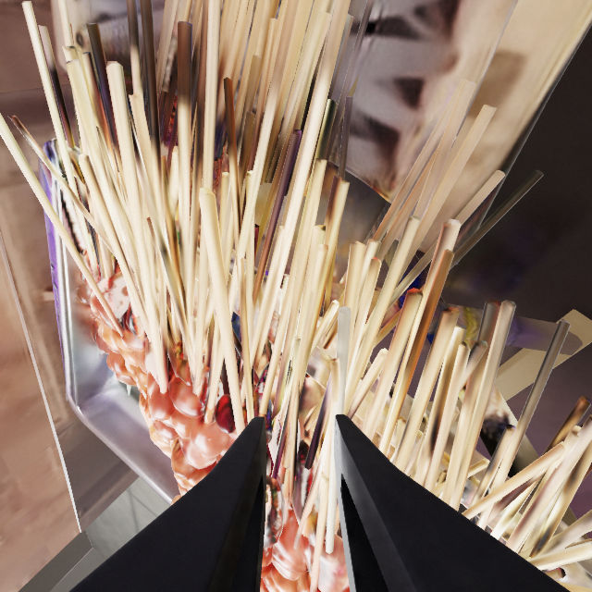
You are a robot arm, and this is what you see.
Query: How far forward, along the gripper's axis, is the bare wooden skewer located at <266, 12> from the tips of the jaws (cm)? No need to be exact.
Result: About 11 centimeters
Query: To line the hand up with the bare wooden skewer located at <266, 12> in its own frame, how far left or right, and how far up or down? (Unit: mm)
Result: 11 millimeters left; 119 millimeters up
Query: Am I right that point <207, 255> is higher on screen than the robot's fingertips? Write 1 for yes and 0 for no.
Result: 1
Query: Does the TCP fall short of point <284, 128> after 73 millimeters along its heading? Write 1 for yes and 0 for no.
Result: 1
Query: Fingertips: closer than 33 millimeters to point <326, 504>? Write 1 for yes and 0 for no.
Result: 0
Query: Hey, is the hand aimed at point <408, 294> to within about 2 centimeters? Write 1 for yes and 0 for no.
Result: 0
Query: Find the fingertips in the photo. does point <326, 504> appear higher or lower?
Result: Lower
